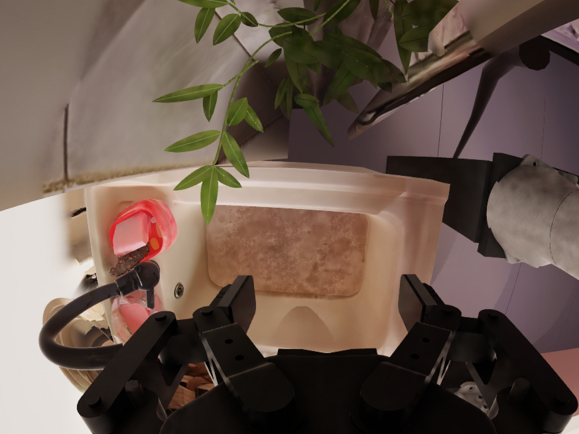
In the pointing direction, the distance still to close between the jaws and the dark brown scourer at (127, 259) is 22.8 centimetres.
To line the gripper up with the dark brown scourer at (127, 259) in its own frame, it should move 31.4 centimetres left and 6.6 centimetres down.
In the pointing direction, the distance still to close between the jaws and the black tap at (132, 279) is 22.4 centimetres.
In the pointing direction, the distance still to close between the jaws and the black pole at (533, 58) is 9.6 centimetres.
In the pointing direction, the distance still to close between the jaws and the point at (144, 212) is 28.4 centimetres.
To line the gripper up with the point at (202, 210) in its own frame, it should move 10.9 centimetres left and 2.7 centimetres up.
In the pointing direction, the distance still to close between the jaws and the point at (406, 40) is 11.6 centimetres.
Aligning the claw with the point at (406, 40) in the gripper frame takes 7.1 centimetres right and 18.1 centimetres up.
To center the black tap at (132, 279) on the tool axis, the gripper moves 30.8 centimetres left and 9.7 centimetres down.
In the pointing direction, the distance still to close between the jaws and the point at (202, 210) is 10.1 centimetres.
